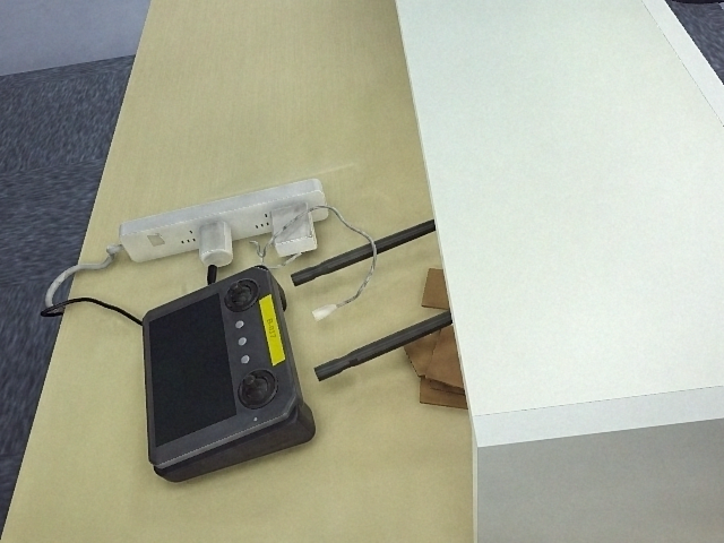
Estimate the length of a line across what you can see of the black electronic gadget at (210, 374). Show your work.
Physical span: about 14.6 cm
Edges: (144, 390), (292, 356)
Apparent span = sqrt((292 - 144)^2 + (390 - 356)^2) = 152 px
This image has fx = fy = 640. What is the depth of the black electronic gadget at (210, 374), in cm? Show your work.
Distance from the camera = focal length * physical span / apparent span = 640 * 14.6 / 152 = 61.5 cm
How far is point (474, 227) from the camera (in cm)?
37.4
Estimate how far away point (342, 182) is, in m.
0.78
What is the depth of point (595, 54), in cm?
46.0
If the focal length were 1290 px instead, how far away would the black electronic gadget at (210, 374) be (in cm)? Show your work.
Distance from the camera = focal length * physical span / apparent span = 1290 * 14.6 / 152 = 123.9 cm
